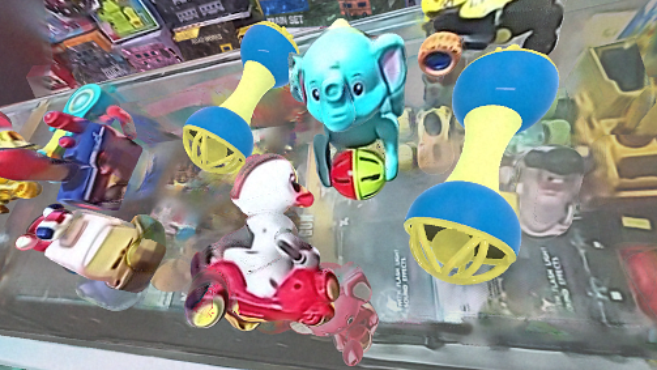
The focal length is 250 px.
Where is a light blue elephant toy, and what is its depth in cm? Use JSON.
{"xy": [353, 86], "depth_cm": 12.9}
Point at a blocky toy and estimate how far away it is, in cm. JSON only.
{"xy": [128, 251], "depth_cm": 21.7}
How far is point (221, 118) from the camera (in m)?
0.219
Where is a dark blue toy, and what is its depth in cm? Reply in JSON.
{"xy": [96, 148], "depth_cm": 26.7}
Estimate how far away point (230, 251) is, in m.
0.189
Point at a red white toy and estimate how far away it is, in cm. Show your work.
Position in the image: (272, 262)
Edge pixels: (262, 154), (262, 322)
Size in the image = 322 − 154 = 168 px
Actual size ≈ 12.2 cm
Depth = focal length × actual size / size in the image = 250 × 12.2 / 168 = 18.2 cm
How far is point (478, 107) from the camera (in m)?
0.172
